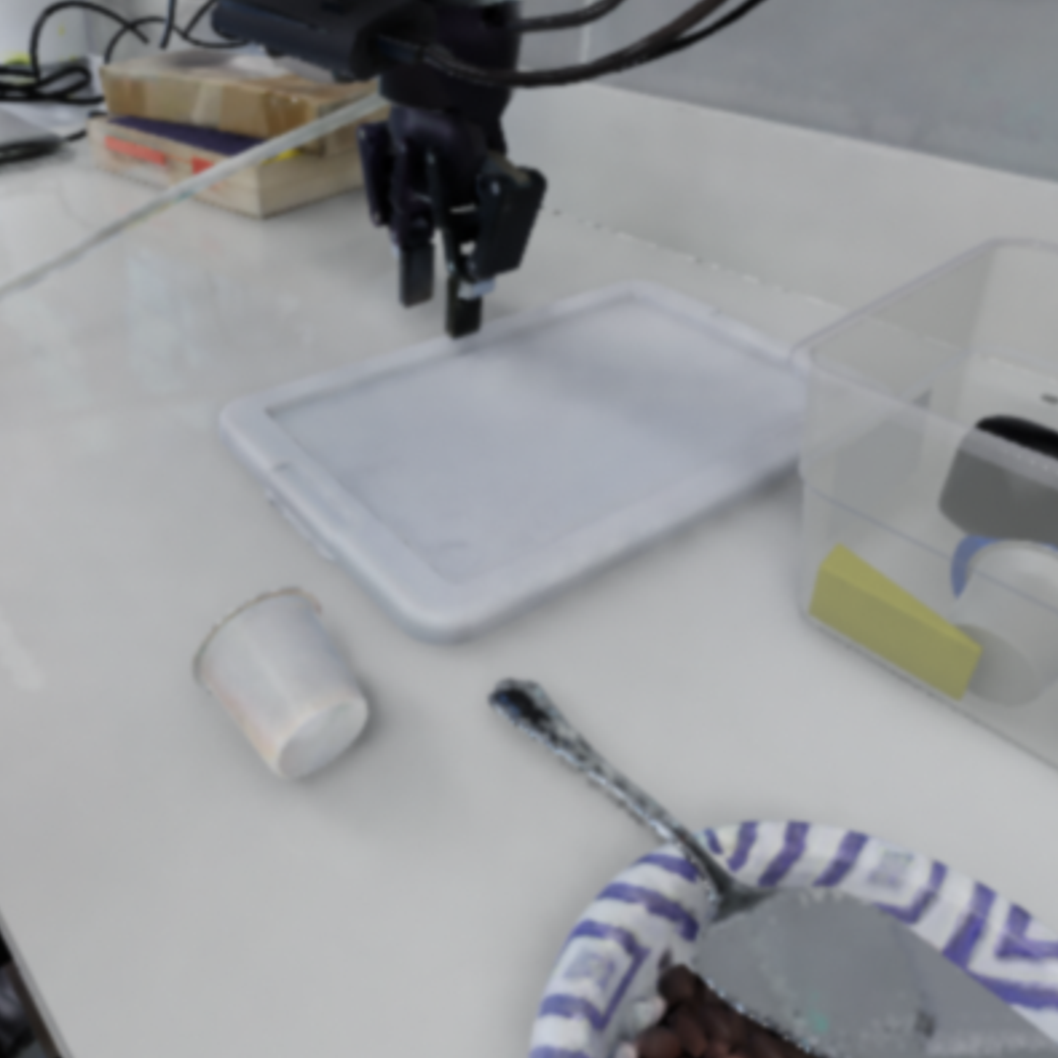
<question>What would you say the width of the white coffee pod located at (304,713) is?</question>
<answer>Just about 0.039 metres.</answer>
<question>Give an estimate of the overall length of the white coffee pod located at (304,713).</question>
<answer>close to 0.060 metres</answer>
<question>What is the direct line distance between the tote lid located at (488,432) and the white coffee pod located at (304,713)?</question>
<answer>Best guess: 0.220 metres.</answer>
